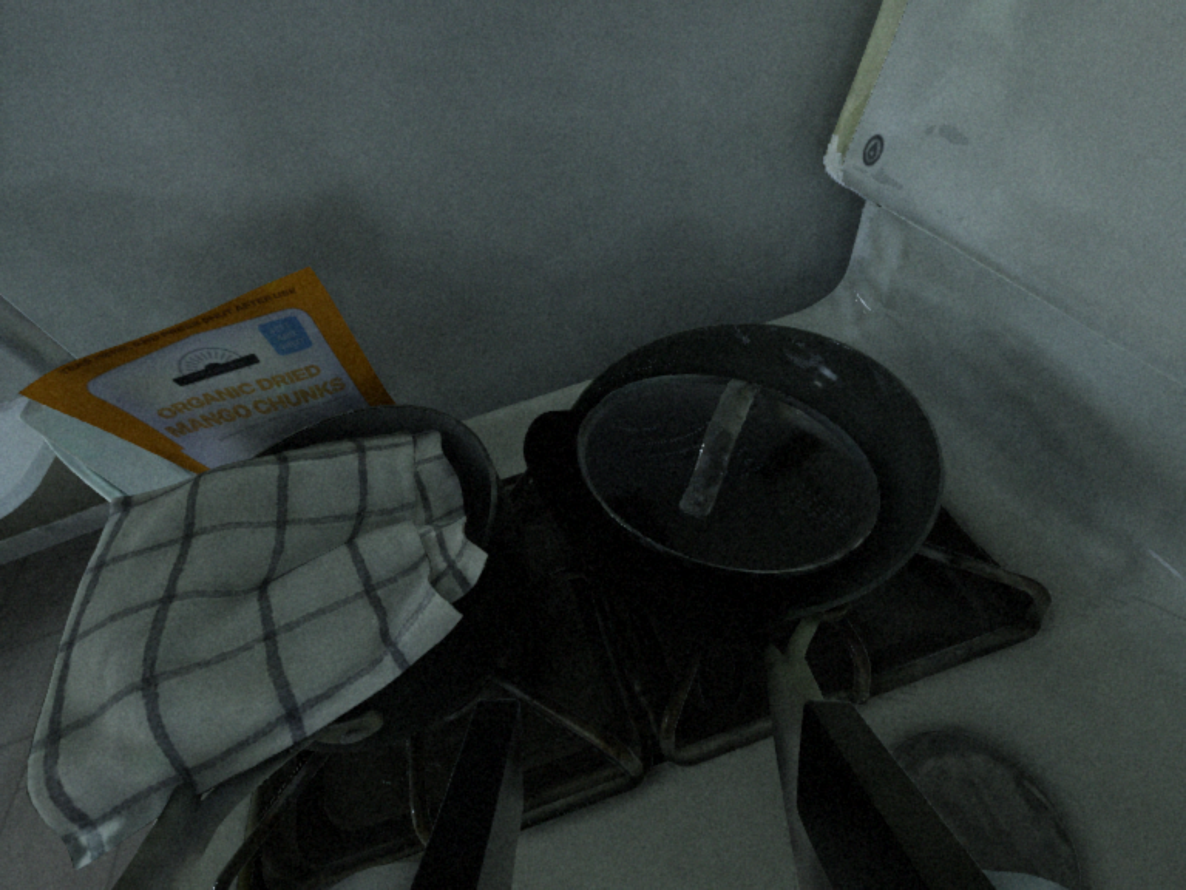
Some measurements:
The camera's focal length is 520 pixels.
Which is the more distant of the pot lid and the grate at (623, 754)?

It would be the pot lid.

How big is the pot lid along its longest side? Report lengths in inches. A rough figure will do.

I make the pot lid about 7 in.

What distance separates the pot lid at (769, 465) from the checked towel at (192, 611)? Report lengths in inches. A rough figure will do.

Around 11 in.

